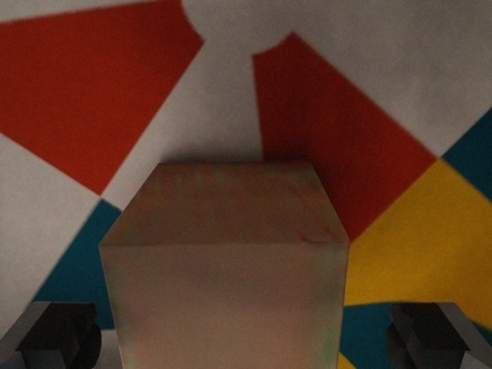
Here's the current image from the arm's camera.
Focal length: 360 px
Aligning the TCP with the surface at (487,325) requires a shift to the right.
For the jaws to point directly at the surface at (455,84), the camera frame direction is up.
In the plane perpendicular to the gripper's axis, the tool must move to align with the surface at (11,31) by 0.079 m to the left and 0.071 m up.
Measured in the wrist cam image, the surface at (487,325)'s vertical distance from the end effector's aim line is 0.037 m down.
Relative to my fingers, the surface at (455,84) is on my right.
The forward offset of the surface at (487,325) from the gripper's fingertips along the gripper's pointing direction is 0.036 m.
